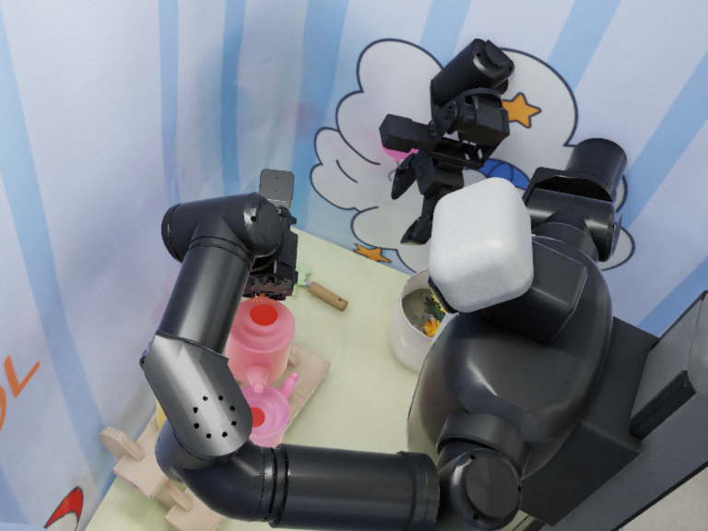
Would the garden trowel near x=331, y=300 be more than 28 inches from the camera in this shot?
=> Yes.
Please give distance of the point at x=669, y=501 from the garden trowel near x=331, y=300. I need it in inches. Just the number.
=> 53.2
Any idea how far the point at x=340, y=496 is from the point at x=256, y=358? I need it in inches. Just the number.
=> 15.7
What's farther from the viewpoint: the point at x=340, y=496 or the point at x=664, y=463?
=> point at x=664, y=463
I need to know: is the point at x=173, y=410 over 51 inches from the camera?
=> No.
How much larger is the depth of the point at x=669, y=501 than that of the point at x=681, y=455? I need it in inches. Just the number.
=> 56.4
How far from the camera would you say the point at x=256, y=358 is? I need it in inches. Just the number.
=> 46.4
